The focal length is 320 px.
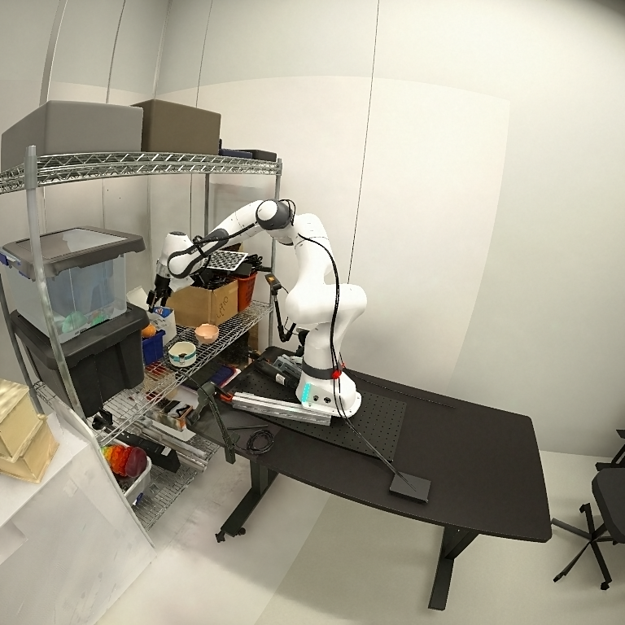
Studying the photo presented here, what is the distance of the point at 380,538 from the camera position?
4.218 ft

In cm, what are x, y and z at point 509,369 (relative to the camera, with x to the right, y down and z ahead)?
(121.2, 34.9, 168.9)

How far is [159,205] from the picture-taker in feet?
6.753

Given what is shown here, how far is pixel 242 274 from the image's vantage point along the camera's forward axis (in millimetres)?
1745

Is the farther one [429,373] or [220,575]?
[429,373]

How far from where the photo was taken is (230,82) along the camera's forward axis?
1.576 metres

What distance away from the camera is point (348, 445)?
917 millimetres

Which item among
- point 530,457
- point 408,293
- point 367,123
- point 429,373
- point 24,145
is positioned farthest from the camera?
point 429,373

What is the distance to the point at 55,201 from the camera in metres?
1.333

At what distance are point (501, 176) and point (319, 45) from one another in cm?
122.8

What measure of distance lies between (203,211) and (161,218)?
1.320ft

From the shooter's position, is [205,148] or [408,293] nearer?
[205,148]

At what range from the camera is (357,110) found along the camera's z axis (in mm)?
1452

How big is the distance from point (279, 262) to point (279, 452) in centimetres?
127.6

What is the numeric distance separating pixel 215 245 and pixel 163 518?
134.9 centimetres

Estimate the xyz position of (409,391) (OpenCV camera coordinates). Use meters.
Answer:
(0.389, 0.317, 1.208)

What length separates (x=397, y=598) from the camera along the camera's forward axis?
97.3 centimetres
